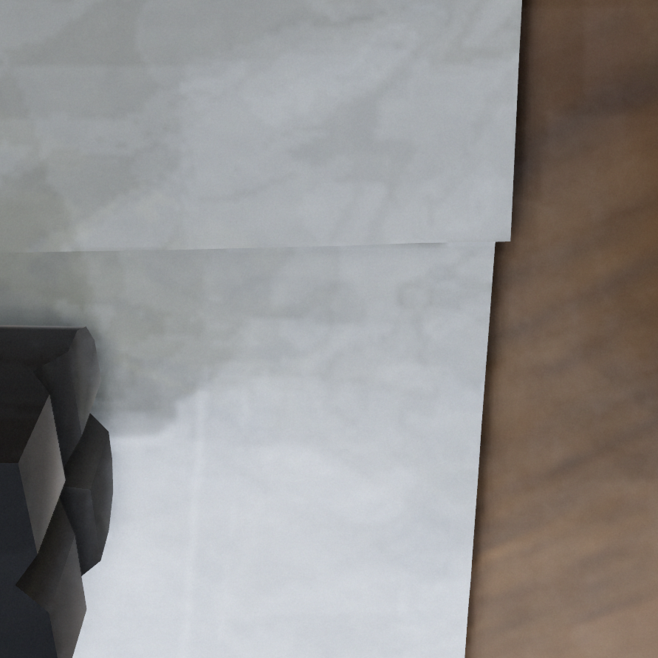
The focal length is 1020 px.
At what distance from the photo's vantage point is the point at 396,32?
0.205ft

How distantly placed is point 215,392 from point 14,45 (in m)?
0.028

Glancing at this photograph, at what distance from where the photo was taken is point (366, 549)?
0.282ft

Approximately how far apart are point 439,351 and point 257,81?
0.079 feet

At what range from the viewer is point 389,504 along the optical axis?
83mm

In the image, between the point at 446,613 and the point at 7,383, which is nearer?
the point at 7,383

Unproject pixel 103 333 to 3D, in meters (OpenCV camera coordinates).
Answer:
(-0.016, 0.000, 0.074)

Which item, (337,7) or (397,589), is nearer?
(337,7)

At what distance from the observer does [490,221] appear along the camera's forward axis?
0.226 feet

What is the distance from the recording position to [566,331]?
77 mm

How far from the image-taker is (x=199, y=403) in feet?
0.255

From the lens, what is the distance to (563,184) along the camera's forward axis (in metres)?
0.071

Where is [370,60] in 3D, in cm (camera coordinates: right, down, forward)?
(0.3, -1.7, 6.3)

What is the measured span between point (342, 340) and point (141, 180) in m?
0.018

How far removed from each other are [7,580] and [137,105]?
3.0 cm

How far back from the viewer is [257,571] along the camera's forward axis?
0.087m

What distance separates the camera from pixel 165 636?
3.60 inches

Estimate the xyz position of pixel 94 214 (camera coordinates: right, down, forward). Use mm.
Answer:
(-16, -8, 69)
